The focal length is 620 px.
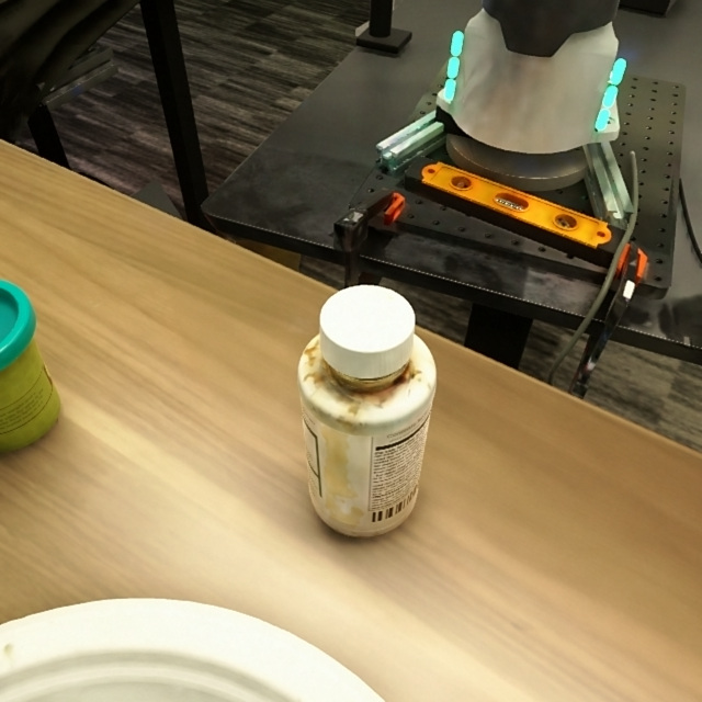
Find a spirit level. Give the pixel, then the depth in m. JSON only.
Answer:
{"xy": [482, 201], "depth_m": 0.593}

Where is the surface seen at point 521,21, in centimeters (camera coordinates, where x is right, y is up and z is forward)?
(14.5, 28.1, 53.0)

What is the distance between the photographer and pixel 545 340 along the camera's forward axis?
1.76 meters

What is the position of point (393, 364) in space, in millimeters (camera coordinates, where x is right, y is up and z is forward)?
(12, -4, 170)

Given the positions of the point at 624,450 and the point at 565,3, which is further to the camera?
the point at 565,3

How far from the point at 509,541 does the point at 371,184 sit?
475 mm

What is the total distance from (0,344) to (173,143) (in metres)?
1.27

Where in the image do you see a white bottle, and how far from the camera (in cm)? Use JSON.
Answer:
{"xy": [351, 448], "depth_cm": 18.3}

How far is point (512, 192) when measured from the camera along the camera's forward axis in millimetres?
606

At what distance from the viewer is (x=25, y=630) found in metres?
0.18

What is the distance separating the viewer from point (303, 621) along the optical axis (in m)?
0.21

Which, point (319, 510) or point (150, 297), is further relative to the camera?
point (150, 297)

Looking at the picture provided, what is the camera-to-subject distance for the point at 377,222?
0.61m

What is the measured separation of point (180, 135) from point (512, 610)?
1.32 meters

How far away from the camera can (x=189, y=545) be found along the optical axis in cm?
22.6

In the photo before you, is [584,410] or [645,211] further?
[645,211]

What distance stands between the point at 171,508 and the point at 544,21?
498 mm

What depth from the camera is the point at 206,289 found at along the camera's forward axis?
1.044 feet

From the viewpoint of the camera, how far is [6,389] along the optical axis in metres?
0.23
